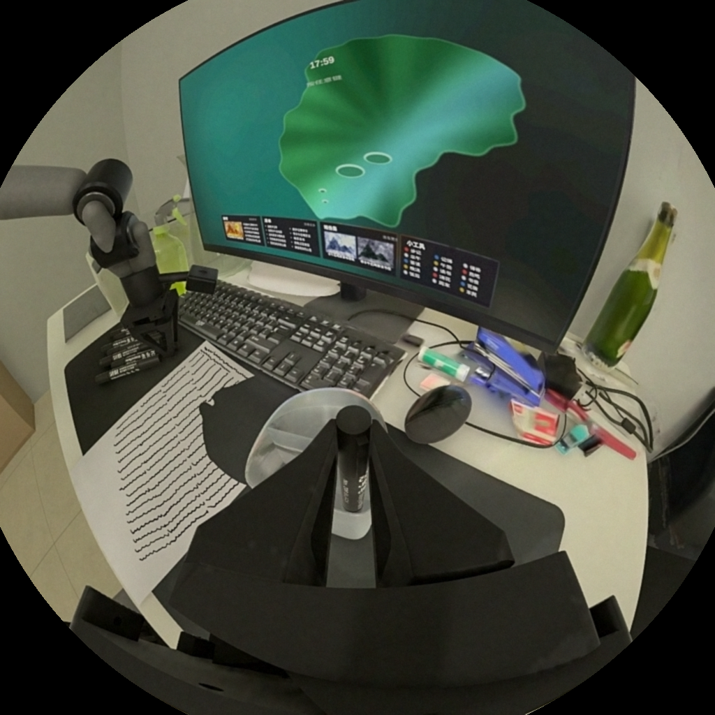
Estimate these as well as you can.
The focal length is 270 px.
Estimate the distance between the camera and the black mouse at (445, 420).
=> 258 mm.
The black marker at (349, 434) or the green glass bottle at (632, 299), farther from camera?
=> The green glass bottle.
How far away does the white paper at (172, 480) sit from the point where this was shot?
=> 222 mm.
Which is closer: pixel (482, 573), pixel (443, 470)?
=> Pixel (482, 573).
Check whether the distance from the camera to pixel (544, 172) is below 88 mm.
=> No.
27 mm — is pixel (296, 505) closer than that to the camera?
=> No.
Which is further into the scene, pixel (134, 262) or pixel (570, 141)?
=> Pixel (134, 262).
